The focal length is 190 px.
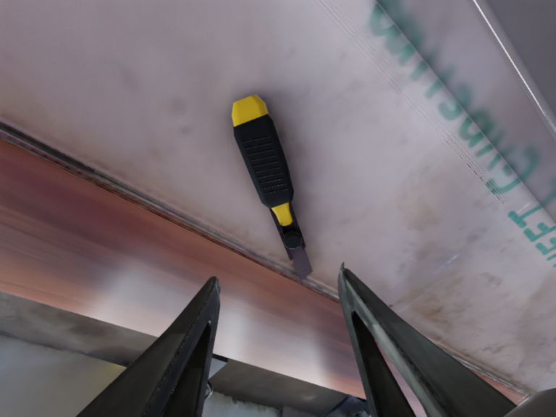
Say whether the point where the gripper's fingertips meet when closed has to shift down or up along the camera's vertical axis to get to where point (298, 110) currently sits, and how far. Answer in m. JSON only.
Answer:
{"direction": "up", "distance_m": 0.120}

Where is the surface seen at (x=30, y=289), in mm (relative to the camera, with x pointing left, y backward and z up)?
(268, -204, -88)

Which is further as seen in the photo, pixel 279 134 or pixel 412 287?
pixel 412 287

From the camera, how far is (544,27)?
10.1 cm

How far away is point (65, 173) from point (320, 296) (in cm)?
28.6

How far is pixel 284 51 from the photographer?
0.455 ft

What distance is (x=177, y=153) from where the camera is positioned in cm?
16.4

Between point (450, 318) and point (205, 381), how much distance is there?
0.387 m

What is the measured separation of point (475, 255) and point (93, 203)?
0.430 meters

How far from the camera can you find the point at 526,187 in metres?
0.202

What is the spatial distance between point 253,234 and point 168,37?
0.173 m

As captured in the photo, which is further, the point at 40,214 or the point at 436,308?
the point at 436,308

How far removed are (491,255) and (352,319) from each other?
0.288 m

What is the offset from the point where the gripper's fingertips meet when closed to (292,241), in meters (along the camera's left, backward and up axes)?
(-0.013, -0.085, 0.006)

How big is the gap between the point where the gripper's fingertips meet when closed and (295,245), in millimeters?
90

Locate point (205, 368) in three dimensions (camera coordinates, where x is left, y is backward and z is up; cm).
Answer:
(3.0, -7.9, -6.8)

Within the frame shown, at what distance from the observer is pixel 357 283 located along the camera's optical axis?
0.086 meters

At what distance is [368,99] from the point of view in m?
0.156

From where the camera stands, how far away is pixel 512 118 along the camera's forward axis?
14.0 cm

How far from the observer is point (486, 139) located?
6.99 inches

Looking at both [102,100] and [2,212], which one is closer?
[102,100]

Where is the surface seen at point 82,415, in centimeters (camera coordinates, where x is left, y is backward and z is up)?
(4.4, -4.2, -4.6)

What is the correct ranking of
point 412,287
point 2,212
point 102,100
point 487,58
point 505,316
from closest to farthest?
point 487,58 → point 102,100 → point 2,212 → point 412,287 → point 505,316

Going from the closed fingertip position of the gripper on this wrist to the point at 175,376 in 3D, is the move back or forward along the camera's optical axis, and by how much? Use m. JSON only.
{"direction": "back", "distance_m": 0.047}

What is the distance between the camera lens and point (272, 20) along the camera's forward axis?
0.131 m

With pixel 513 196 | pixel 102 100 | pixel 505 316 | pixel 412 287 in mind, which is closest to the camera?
pixel 102 100

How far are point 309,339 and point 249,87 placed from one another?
326 mm
